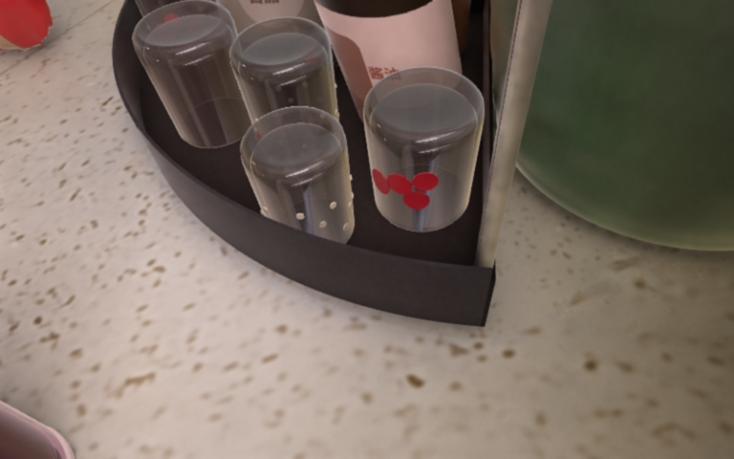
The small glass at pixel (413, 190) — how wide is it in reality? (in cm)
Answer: 5.0 centimetres.
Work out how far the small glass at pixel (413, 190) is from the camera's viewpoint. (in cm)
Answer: 23.3 centimetres.
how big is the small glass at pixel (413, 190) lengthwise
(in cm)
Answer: 7.9 centimetres.
